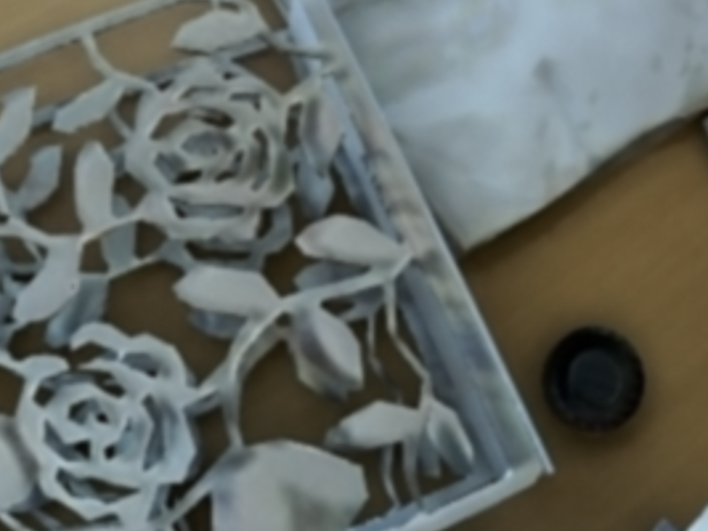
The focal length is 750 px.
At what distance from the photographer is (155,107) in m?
0.184

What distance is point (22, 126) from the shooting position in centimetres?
17.9

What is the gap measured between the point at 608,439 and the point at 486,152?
0.308 feet

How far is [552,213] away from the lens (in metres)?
0.232

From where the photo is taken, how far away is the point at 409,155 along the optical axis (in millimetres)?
223

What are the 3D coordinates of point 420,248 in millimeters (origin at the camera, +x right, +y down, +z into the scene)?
(16, -4, 180)

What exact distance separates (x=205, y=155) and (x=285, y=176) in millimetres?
20

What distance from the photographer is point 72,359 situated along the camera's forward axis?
0.199 m

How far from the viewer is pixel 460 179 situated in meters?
0.221

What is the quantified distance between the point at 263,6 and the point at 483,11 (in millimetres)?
74

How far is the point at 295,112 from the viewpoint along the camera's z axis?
0.749 feet

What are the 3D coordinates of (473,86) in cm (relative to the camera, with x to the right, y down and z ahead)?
(3.8, -5.6, 23.0)

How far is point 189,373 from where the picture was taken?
20.1cm

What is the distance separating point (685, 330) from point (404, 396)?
9.5 centimetres

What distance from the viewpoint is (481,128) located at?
0.228 metres

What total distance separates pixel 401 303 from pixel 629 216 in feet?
0.275

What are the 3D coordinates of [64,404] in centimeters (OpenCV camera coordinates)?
(-6.5, 3.2, 16.2)
